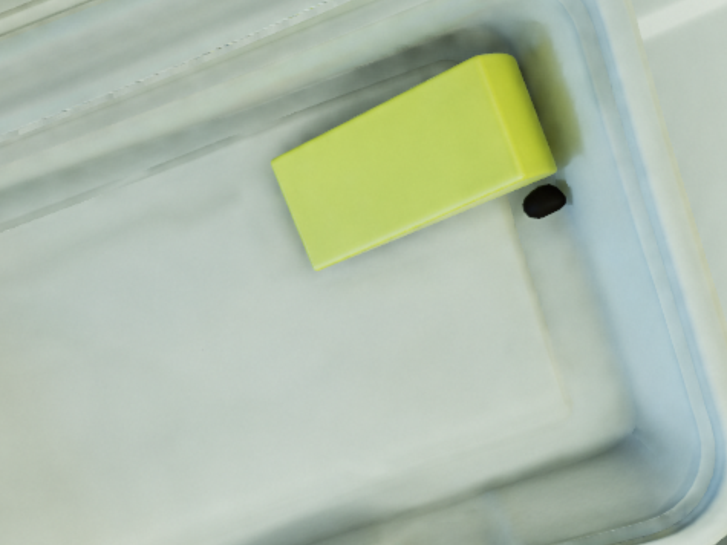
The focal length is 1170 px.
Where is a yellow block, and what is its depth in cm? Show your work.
Position in the image: (461, 129)
Opposite edges: (289, 208), (534, 106)
Size in the image = √((534 - 289)² + (208 - 106)²) = 265 px
Physical size ≈ 6.2 cm
Depth = focal length · physical size / size in the image = 1170 · 6.2 / 265 = 27.4 cm
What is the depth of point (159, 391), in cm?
29.7
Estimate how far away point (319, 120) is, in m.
0.283
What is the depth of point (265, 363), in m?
0.294
